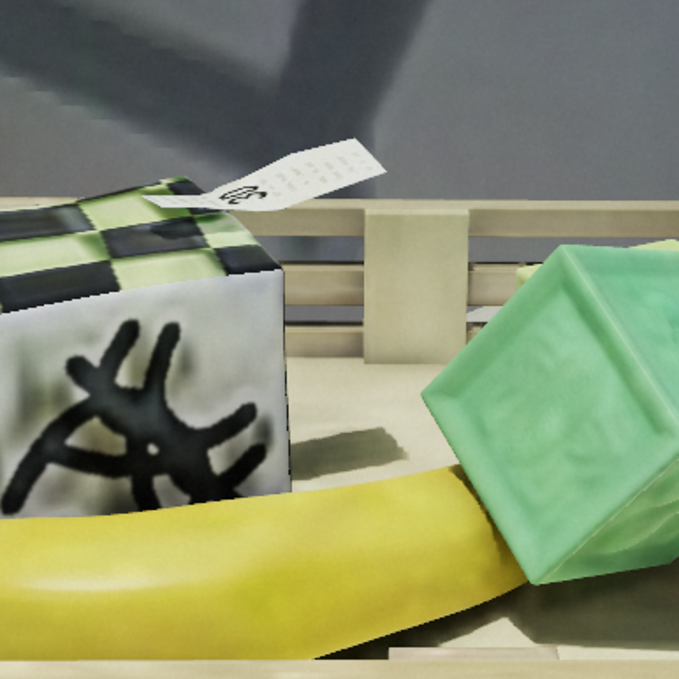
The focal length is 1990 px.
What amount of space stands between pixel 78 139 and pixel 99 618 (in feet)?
2.786

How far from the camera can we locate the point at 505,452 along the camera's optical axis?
442mm

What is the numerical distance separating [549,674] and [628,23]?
83.4 cm

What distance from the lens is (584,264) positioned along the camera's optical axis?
43.1 centimetres

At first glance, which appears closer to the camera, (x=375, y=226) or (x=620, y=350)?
(x=620, y=350)

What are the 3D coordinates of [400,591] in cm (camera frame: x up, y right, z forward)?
(-5.5, 1.3, 42.9)

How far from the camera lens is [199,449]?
17.82 inches

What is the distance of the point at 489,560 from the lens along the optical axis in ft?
1.460

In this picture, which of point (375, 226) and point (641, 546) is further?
point (375, 226)

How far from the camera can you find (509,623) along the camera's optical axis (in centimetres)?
45.5

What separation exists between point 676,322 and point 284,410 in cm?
9.3

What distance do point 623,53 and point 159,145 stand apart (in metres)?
0.288

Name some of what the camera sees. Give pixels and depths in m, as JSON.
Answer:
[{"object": "green block", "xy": [595, 452], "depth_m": 0.424}]

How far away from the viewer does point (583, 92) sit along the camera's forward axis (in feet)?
3.773

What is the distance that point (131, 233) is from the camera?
0.473 meters

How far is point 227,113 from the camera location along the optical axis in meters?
1.202

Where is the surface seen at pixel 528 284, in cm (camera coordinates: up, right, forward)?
(1.2, 4.1, 43.5)

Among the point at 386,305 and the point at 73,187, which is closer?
the point at 386,305
